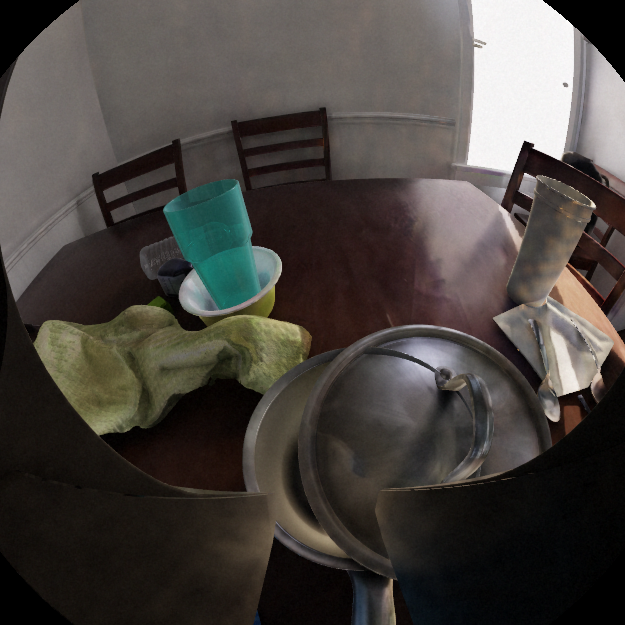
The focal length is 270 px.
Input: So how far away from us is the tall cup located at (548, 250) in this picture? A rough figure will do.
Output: I'd say 24 centimeters.
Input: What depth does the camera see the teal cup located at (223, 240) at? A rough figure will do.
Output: Looks like 25 centimeters.
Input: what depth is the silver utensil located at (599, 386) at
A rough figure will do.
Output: Roughly 20 centimeters.
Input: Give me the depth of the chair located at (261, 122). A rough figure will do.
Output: Close to 96 centimeters.
